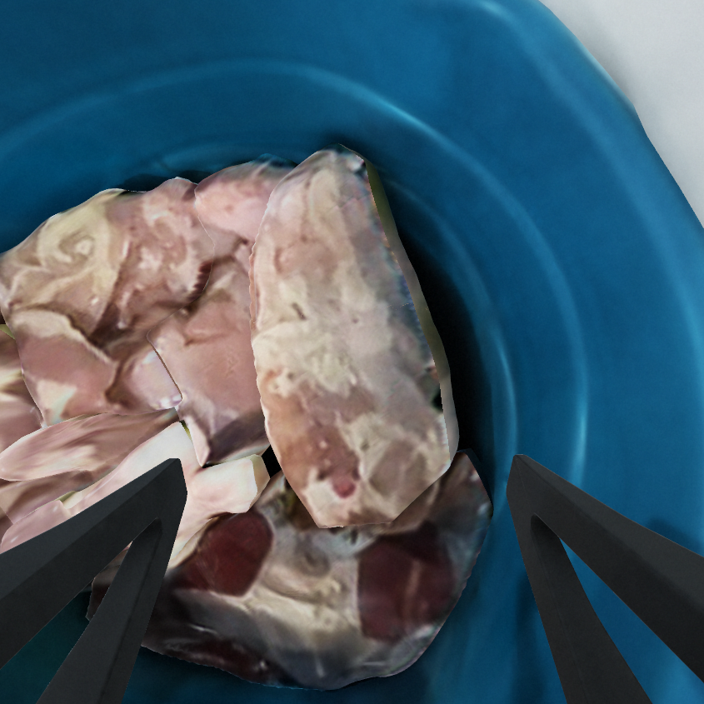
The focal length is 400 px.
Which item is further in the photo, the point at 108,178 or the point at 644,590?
the point at 108,178

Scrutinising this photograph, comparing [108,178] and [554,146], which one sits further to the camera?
[108,178]

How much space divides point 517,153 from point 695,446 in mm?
136

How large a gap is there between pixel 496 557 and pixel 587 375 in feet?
0.34

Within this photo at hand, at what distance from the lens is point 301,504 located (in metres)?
0.22

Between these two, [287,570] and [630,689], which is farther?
[287,570]

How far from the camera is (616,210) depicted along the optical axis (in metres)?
0.15

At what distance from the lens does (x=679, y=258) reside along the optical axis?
136 mm

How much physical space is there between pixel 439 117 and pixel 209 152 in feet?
0.48

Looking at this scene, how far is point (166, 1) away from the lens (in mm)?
170

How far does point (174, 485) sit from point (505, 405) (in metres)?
0.18

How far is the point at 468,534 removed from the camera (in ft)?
0.73

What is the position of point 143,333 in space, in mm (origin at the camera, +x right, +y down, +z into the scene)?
(-118, -11, 230)

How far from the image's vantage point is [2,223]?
0.748 ft

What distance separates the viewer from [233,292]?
0.24m

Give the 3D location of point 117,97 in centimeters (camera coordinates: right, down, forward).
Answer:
(-12.5, -13.5, 20.8)

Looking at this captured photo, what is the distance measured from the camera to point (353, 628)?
221 mm

